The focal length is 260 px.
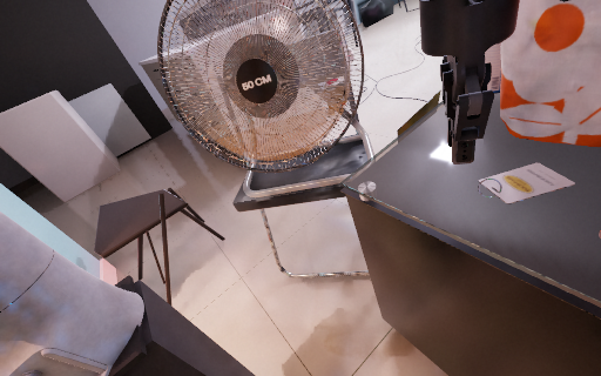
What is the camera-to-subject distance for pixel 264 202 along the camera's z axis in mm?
814

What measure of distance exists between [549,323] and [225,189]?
174.9 centimetres

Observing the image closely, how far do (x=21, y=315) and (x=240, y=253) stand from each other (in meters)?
1.058

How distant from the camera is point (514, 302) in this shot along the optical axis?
0.328 meters

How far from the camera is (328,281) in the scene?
3.387ft

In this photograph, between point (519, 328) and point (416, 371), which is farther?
point (416, 371)

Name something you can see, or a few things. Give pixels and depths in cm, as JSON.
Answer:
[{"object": "black fan", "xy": [268, 69], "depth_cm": 59.6}, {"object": "white card", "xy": [521, 189], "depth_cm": 33.6}]

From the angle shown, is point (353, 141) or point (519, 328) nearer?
point (519, 328)

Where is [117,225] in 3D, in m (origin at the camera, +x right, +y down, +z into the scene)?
(-0.753, 0.153, 1.086)

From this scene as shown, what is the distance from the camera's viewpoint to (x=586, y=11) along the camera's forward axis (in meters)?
0.288

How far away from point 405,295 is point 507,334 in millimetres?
210

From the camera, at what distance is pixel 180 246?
1.518m

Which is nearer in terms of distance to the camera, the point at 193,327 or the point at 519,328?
the point at 519,328

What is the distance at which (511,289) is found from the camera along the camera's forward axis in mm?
320

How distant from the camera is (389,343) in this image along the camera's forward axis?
80.2cm

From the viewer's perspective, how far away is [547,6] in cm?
31.7

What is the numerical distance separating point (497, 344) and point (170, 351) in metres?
0.495

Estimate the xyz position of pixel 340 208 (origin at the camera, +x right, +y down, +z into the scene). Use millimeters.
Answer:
(204, 103, 1324)
